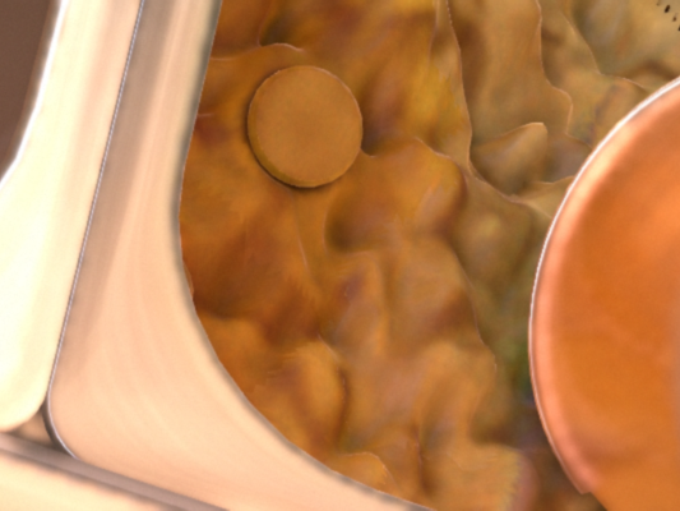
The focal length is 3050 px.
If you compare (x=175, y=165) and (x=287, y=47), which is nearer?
(x=175, y=165)

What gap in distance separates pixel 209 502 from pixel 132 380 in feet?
0.083

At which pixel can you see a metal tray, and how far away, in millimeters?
[121, 406], 529 millimeters

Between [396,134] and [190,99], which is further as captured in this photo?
[396,134]

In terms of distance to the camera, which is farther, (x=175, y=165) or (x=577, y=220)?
(x=577, y=220)

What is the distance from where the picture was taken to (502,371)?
2.317 feet

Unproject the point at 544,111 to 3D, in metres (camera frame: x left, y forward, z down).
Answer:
(-0.051, 0.758, -0.036)

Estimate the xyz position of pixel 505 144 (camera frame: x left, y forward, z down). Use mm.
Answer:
(-40, 744, -27)

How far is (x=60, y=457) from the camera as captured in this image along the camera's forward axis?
0.518 meters

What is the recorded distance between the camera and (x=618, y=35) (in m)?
0.789

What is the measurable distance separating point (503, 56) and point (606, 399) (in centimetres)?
12.0

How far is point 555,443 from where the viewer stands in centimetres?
69.2

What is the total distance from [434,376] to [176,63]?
154 millimetres

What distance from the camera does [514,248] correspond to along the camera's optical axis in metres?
0.717

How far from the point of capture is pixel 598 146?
2.237ft

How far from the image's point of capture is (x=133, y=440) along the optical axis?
1.732 ft

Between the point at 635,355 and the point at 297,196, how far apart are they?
0.310ft

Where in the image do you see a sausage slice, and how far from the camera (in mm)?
[308, 150], 698 mm

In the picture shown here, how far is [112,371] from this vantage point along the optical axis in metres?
0.531
